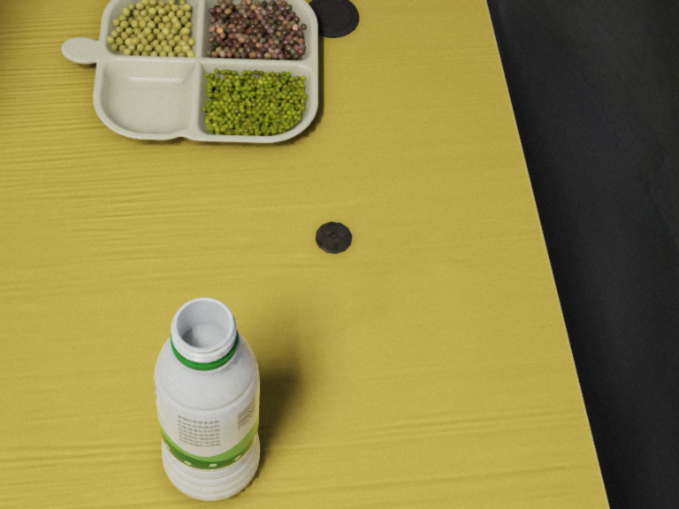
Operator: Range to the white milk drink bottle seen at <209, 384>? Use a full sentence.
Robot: The z-distance from the camera to the white milk drink bottle seen at <209, 384> is 69.8 cm.
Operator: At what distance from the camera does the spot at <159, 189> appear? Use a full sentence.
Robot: From the lens, the spot at <159, 189> is about 95.1 cm away.
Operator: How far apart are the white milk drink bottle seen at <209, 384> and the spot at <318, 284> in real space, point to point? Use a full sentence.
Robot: As the crow flies, the white milk drink bottle seen at <209, 384> to the spot at <318, 284> is 23.2 cm.
